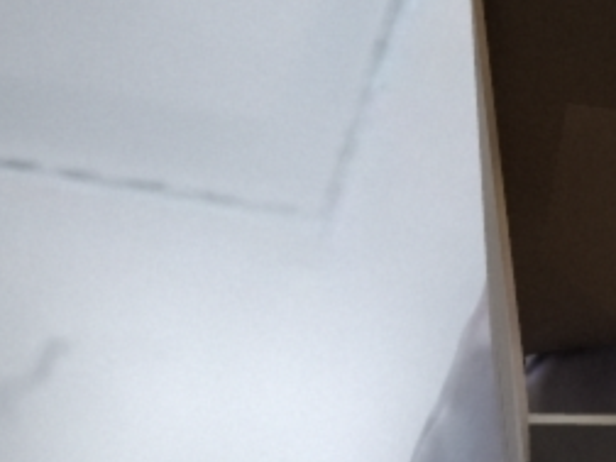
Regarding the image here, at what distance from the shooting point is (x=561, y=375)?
2.522 feet

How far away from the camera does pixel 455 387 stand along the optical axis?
813 millimetres

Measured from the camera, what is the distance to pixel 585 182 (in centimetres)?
69.2

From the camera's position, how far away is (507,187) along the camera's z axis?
70.0 centimetres

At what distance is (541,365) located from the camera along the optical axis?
77.7 cm

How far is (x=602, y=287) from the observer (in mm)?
741

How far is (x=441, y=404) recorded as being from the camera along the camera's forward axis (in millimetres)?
824
